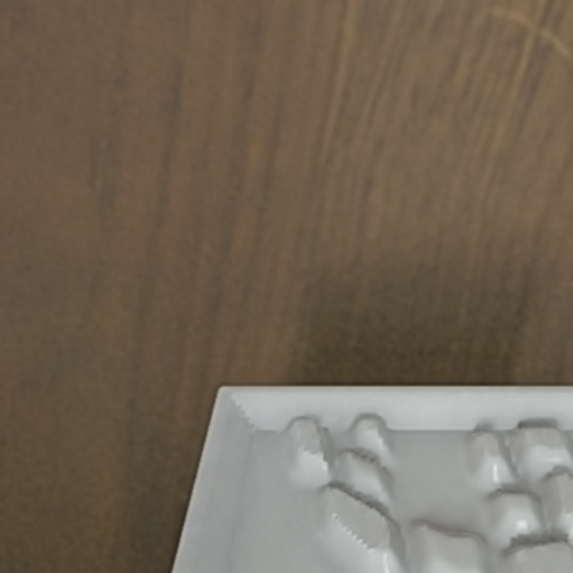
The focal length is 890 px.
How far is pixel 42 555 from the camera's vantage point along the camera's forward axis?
292 millimetres

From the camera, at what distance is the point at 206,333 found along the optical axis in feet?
0.751

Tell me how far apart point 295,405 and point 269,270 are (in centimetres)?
10.0

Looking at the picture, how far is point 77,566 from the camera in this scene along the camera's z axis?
0.294 m

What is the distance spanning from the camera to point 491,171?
0.191m

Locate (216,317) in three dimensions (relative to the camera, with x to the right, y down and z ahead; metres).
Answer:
(-0.017, 0.007, 0.225)

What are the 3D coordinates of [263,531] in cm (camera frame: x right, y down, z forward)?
(-0.2, 2.8, 10.4)

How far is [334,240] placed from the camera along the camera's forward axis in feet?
0.679

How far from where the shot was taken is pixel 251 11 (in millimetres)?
177

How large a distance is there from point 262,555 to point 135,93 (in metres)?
0.118

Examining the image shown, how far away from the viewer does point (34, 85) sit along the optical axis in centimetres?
19.3

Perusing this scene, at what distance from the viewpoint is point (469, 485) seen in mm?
106

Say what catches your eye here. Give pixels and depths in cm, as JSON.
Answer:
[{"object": "white cube", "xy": [471, 558], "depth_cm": 9.4}]
